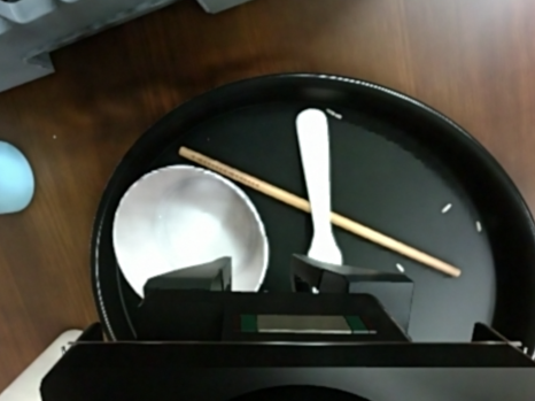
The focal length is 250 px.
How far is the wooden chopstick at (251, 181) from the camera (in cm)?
20.5
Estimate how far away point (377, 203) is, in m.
0.193
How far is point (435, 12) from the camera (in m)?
0.167
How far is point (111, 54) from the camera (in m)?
0.217
